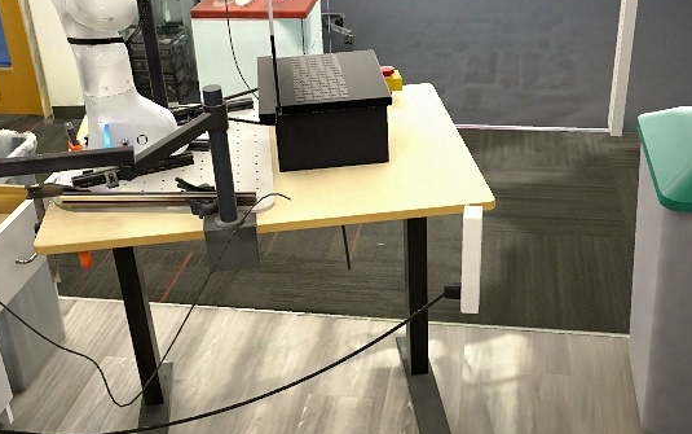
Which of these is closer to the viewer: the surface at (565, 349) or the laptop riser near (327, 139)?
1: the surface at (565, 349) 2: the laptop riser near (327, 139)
2: the laptop riser near (327, 139)

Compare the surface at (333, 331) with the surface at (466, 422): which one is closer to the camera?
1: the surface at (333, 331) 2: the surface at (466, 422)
2: the surface at (466, 422)

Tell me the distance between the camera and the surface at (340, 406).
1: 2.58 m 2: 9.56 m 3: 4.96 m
1: 2.58 m

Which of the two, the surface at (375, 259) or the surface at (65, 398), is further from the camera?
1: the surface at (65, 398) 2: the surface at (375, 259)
2: the surface at (375, 259)

